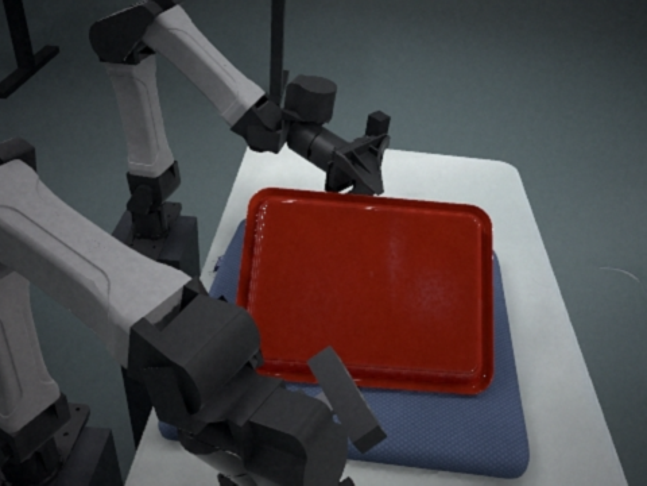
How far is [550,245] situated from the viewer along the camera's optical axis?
8.001 feet

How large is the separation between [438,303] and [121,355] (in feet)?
1.570

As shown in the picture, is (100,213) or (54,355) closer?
(54,355)

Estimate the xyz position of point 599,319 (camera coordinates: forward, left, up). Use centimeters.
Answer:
(210.7, -94.6, -26.1)

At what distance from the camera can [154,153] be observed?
3.442ft

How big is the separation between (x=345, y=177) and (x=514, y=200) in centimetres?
51.3

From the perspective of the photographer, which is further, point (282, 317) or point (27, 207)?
point (282, 317)

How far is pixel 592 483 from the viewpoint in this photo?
753mm

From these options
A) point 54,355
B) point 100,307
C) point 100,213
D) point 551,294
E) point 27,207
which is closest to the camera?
point 100,307

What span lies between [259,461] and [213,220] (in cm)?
202.4

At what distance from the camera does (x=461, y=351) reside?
0.800 meters

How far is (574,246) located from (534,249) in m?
1.441

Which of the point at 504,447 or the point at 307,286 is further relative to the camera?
the point at 307,286

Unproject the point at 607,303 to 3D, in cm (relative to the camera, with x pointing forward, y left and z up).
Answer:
(217.9, -100.7, -21.3)

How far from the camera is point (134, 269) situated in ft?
1.477

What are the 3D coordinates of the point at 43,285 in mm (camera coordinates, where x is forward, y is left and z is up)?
(471, 207, -31)

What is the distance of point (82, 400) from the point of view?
67.08 inches

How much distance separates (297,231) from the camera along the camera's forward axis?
844 millimetres

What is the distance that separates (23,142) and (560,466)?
0.696 metres

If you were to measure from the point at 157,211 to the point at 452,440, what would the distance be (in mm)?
667

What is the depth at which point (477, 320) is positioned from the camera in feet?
2.670

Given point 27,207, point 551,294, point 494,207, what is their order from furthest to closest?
1. point 494,207
2. point 551,294
3. point 27,207

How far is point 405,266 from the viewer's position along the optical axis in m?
0.833
